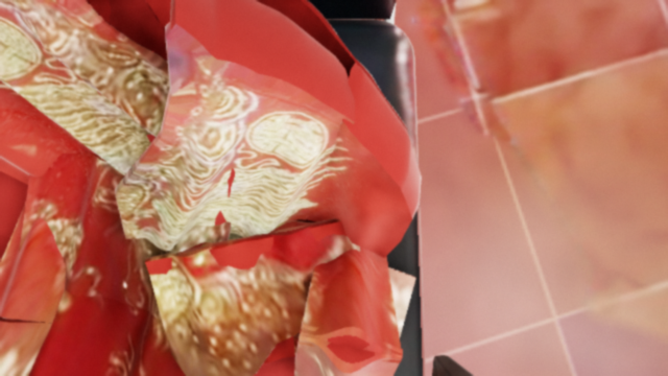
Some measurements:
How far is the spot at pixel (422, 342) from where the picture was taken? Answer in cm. Approximately 43 cm.
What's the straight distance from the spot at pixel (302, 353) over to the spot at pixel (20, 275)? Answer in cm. It's about 22 cm.
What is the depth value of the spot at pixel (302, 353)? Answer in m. Approximately 0.34 m.
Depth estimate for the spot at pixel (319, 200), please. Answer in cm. Its depth is about 36 cm.
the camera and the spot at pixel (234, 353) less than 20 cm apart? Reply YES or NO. NO
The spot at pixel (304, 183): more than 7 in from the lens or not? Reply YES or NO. YES
